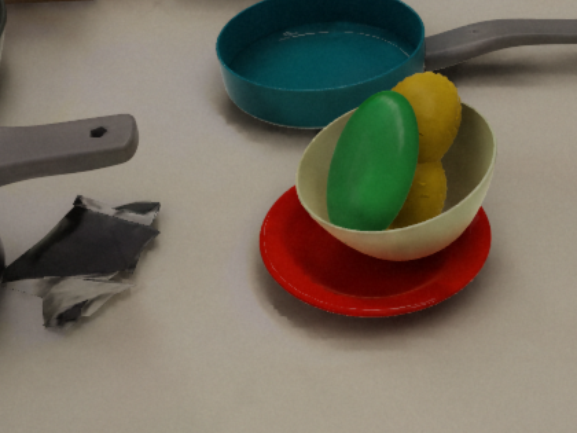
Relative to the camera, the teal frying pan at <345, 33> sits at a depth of 514 millimetres.
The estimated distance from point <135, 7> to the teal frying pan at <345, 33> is 156 millimetres.
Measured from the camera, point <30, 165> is 323 millimetres away.
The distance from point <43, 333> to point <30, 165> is 75 millimetres.
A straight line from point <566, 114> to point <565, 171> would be 46 millimetres long.
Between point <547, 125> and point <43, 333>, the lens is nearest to point <43, 333>.
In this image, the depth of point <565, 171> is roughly 395 millimetres.
